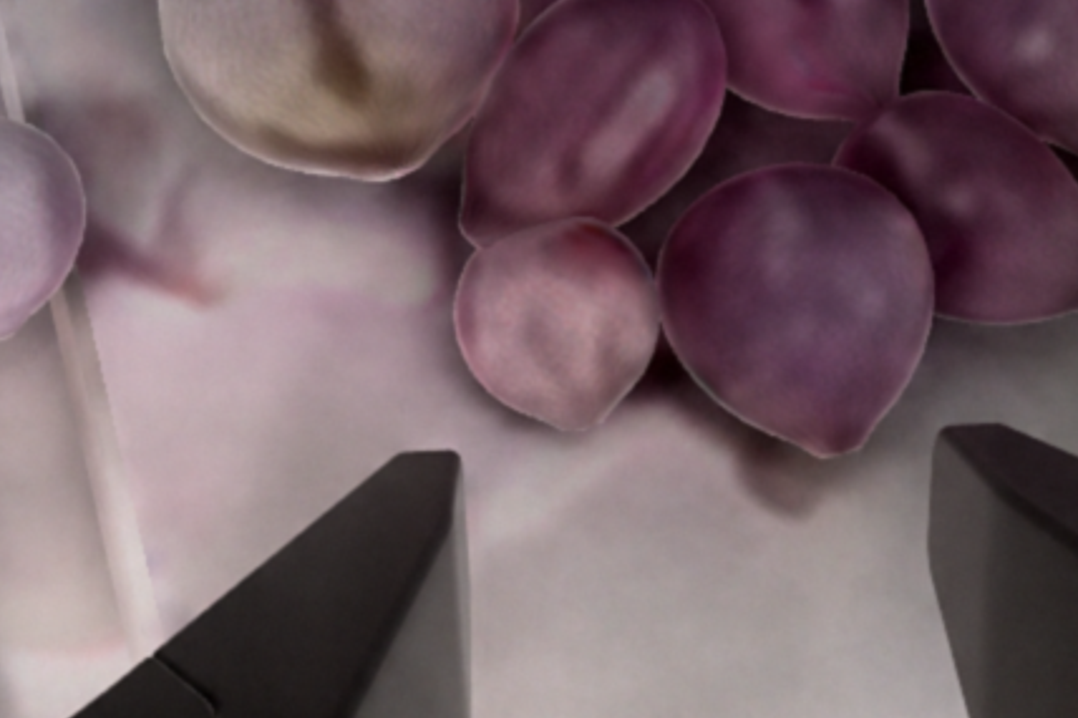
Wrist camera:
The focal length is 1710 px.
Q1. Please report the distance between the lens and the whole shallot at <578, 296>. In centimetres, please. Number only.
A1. 15.8

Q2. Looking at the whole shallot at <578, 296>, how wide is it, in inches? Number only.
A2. 0.8

